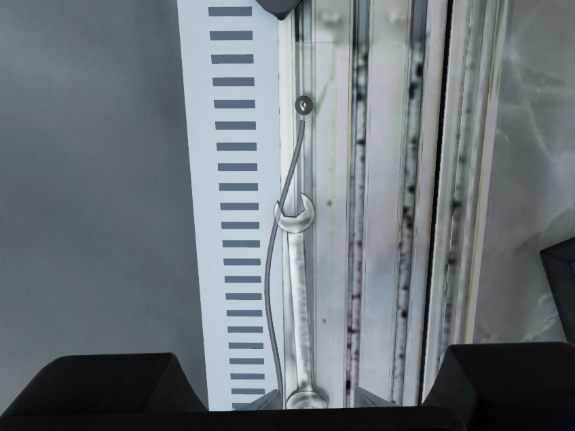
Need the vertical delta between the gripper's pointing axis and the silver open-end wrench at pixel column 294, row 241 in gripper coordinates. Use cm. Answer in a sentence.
It's 4.0 cm up.
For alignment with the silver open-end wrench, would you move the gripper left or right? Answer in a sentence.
That's left.
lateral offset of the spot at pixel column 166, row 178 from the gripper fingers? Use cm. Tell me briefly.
8.7 cm to the left.
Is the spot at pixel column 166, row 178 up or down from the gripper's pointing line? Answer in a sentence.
Go up.
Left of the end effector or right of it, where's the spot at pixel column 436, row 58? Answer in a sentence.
Pretty sure it's right.
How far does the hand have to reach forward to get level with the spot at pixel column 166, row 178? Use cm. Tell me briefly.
9.5 cm along the approach axis.
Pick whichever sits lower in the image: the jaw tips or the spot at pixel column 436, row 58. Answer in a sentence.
In the image, the jaw tips appear lower than the spot at pixel column 436, row 58.
